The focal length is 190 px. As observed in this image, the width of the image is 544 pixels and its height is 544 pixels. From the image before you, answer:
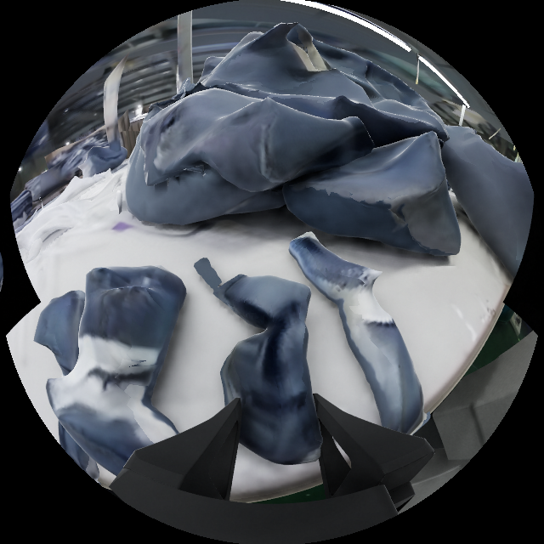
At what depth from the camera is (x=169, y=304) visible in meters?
0.12

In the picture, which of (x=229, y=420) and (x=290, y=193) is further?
(x=290, y=193)

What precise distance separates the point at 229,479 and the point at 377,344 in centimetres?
12.3

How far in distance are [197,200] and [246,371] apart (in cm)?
18.8

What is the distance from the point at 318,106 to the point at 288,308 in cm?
32.7

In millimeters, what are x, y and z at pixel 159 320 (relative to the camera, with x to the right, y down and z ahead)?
(-76, 33, 109)

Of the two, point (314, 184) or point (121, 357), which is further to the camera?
point (314, 184)

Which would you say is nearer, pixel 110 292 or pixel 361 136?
pixel 110 292

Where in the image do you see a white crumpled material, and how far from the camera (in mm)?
(65,217), 300 mm

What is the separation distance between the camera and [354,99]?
235mm

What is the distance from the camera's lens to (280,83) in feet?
0.89

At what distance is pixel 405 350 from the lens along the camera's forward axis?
0.10m

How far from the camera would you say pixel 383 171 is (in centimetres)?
17.6

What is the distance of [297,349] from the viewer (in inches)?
3.79

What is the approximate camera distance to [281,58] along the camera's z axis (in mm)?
226

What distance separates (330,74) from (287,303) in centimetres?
53.8

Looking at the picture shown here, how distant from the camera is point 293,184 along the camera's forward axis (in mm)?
200

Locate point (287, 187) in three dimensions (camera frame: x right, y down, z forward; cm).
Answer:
(1.8, -9.8, 20.4)
